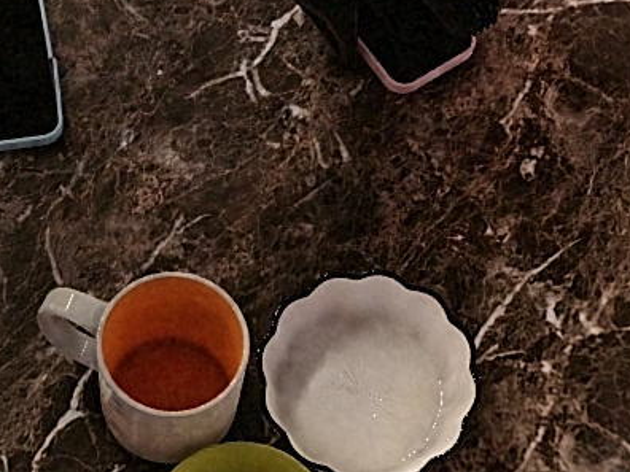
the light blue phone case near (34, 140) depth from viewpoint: 103.8 cm.
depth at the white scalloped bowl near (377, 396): 100.1 cm.
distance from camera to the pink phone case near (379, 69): 108.4 cm.
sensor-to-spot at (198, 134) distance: 106.5 cm.
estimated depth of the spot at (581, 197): 107.7 cm.
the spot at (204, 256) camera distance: 103.2 cm.
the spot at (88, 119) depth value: 106.1 cm.
